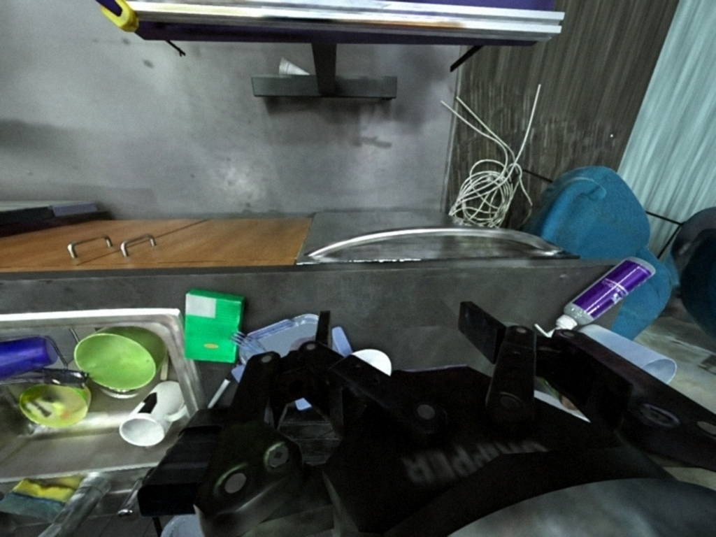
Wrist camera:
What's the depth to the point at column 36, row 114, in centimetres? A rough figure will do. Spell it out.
Ninety-six centimetres
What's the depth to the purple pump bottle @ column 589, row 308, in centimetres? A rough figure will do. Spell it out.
Forty-six centimetres
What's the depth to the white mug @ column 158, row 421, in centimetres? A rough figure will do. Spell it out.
Fifty-two centimetres
